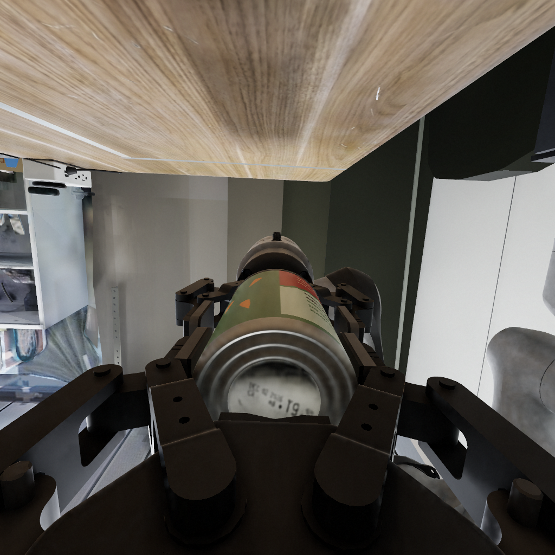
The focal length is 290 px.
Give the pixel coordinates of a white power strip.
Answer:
(44, 175)

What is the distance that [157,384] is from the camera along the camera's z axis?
0.092 meters

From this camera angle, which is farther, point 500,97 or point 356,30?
point 500,97

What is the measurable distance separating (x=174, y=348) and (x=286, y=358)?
2.13 inches

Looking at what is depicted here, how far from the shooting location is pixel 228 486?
0.050m

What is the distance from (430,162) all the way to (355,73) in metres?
1.763

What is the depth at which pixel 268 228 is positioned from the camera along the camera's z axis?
193.7 centimetres

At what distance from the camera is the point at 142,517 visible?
53 mm

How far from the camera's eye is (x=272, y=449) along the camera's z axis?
2.73 inches

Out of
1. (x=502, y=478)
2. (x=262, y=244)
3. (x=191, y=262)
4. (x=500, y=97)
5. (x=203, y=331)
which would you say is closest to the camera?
(x=502, y=478)

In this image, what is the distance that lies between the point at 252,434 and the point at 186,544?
28 mm

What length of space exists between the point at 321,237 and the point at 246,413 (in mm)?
1964

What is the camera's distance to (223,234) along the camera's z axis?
1.947 metres

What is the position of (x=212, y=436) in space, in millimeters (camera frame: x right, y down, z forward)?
(-14, 33, 61)

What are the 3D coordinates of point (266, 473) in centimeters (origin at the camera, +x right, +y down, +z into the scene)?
(-0.2, 4.2, 6.3)

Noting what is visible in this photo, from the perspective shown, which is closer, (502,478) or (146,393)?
(502,478)

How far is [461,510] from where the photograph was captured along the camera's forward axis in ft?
1.479

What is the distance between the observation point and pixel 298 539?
0.164 ft
